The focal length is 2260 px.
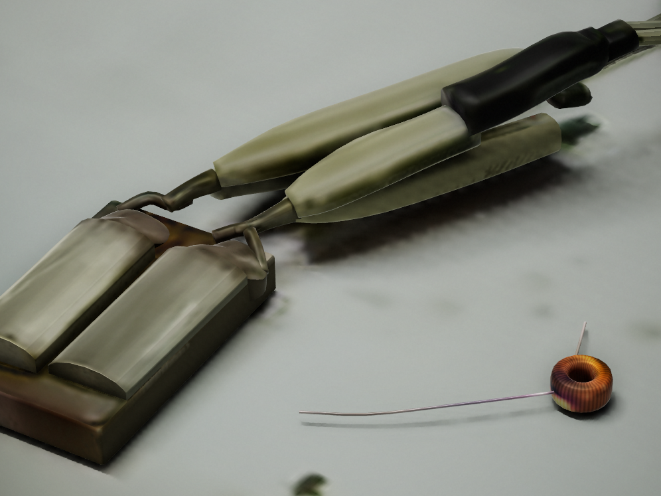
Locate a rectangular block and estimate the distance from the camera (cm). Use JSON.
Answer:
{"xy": [167, 305], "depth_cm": 45.8}

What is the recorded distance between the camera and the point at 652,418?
44.9 centimetres

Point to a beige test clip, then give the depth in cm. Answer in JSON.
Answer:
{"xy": [455, 146], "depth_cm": 49.1}

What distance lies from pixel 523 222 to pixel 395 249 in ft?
0.099

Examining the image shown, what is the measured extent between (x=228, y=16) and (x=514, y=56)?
0.344 ft

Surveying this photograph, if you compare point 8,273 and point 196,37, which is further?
point 196,37

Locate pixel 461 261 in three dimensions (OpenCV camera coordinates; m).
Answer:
(0.029, 0.003, 0.492)

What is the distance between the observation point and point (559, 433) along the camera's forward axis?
0.446 m

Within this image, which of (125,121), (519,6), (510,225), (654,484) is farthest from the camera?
(519,6)

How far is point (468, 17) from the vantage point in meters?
0.575

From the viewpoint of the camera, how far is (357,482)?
1.430 feet

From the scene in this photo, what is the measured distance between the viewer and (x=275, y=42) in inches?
22.33

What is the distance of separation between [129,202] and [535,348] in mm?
94

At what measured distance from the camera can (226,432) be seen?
1.470 feet

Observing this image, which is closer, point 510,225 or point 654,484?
point 654,484

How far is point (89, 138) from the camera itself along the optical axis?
1.751 ft

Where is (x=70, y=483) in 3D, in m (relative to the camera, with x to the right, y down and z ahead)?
(-0.050, 0.046, 0.437)

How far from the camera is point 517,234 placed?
0.500 metres

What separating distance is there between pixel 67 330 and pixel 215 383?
0.105 feet

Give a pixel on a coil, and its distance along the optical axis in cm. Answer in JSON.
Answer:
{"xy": [590, 386], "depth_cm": 44.7}
